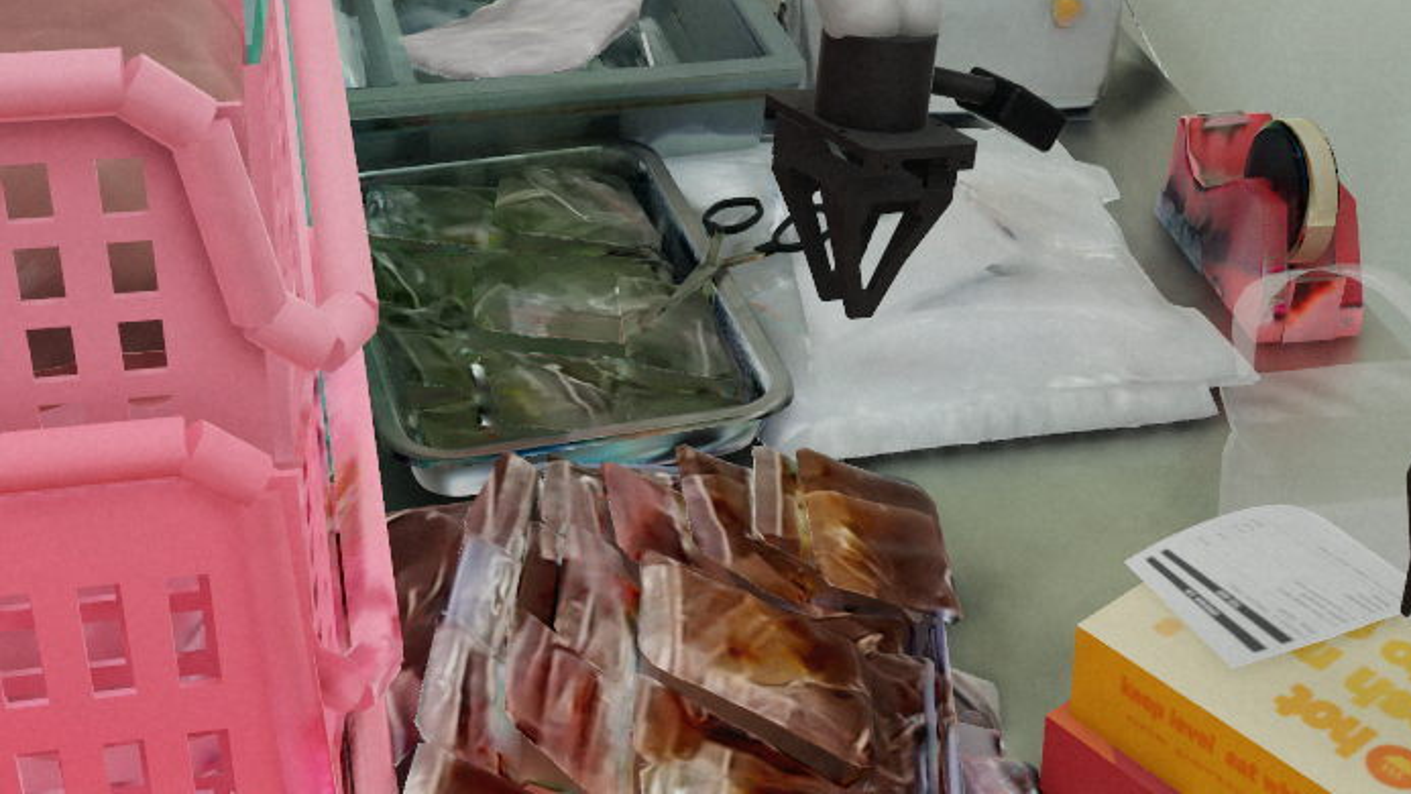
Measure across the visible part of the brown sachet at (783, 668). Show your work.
Physical size ~ 11.6 cm
Opposite edges: (639, 596), (873, 714)
Size in the image = sqrt((873 - 639)**2 + (714 - 596)**2) = 262 px
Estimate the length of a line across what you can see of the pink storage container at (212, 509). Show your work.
Physical size ~ 7.9 cm
Opposite edges: (31, 604), (308, 604)
Size in the image = 308 - 31 = 277 px
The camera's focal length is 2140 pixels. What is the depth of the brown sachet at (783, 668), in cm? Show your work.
Distance from the camera = focal length * physical size / size in the image = 2140 * 11.6 / 262 = 94.7 cm
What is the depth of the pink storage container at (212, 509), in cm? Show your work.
Distance from the camera = focal length * physical size / size in the image = 2140 * 7.9 / 277 = 61.0 cm
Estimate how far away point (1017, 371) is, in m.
1.163
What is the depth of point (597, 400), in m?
1.130
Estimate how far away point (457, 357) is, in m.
1.164
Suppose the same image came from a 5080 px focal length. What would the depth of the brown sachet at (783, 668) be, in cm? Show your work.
Distance from the camera = focal length * physical size / size in the image = 5080 * 11.6 / 262 = 224.9 cm
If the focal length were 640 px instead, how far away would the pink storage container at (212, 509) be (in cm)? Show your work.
Distance from the camera = focal length * physical size / size in the image = 640 * 7.9 / 277 = 18.3 cm
